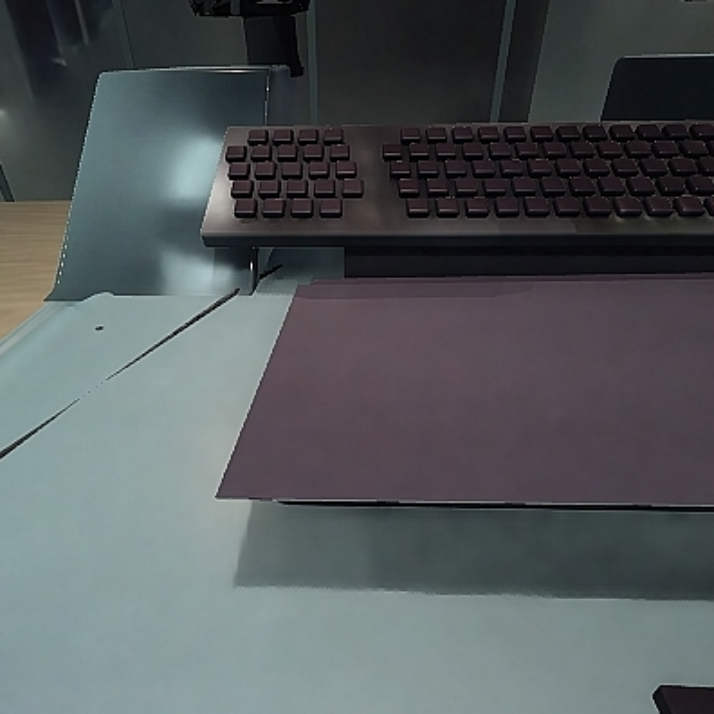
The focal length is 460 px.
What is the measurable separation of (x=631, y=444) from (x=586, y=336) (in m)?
0.09

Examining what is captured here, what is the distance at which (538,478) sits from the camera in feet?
0.43

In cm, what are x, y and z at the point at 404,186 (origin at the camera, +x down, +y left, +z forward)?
(-11.5, -3.2, 31.0)

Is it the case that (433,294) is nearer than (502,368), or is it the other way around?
(502,368)

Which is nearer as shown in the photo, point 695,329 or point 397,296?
point 695,329

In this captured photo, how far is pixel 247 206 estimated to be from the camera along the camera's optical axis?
0.30 meters

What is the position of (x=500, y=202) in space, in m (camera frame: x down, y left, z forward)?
(-0.100, -0.093, 0.303)

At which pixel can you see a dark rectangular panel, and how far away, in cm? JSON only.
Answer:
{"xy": [404, 404], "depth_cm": 16.5}

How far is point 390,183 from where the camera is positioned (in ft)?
1.05

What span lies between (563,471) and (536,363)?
0.232 feet

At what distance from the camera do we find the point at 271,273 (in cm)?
36.5

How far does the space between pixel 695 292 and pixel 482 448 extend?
21.9cm

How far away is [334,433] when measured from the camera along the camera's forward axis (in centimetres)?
14.9

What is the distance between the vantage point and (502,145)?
0.33m

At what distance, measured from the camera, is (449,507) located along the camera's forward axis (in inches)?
6.92

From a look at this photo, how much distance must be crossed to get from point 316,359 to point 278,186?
16.6 cm

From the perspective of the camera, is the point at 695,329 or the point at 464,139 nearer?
the point at 695,329

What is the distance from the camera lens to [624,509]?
17.6 cm
